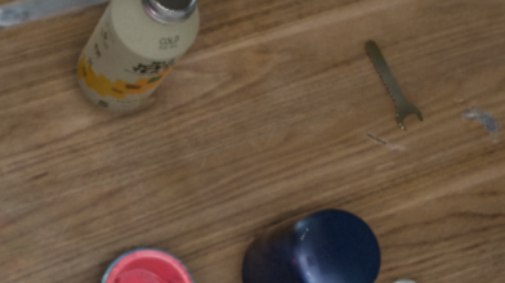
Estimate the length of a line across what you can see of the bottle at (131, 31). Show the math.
Physical size ~ 6.5 cm
Edges: (103, 15), (179, 59)
Apparent size = sqrt((179 - 103)**2 + (59 - 15)**2) = 88 px
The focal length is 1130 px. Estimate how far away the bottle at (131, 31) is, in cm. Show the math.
Distance = focal length * physical size / apparent size = 1130 * 6.5 / 88 = 83.5 cm
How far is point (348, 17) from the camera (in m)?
1.003
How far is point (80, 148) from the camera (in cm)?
91.8
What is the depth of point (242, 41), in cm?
97.3
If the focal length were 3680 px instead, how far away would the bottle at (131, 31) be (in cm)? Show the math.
Distance = focal length * physical size / apparent size = 3680 * 6.5 / 88 = 271.8 cm
